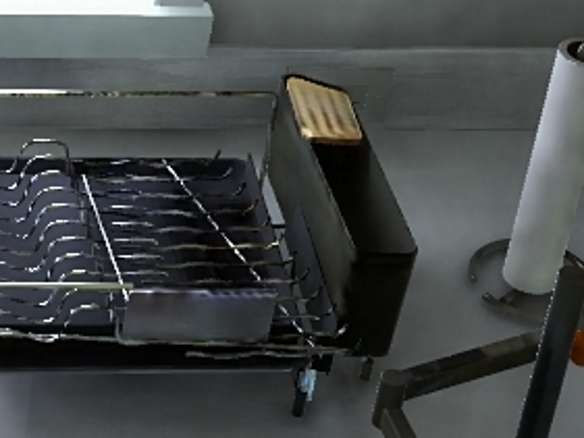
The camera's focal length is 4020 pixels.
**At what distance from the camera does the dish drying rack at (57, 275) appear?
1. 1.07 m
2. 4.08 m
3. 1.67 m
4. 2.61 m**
2

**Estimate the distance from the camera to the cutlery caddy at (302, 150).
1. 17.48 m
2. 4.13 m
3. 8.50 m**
2

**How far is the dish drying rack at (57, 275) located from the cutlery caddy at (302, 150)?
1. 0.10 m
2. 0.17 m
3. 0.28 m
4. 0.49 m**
3

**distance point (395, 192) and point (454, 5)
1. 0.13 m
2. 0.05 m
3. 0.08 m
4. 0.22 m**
4

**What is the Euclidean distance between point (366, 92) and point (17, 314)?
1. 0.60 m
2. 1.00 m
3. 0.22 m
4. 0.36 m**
1

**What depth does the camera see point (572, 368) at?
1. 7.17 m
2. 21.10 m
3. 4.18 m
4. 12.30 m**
3

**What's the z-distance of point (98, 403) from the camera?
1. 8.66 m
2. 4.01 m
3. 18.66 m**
2

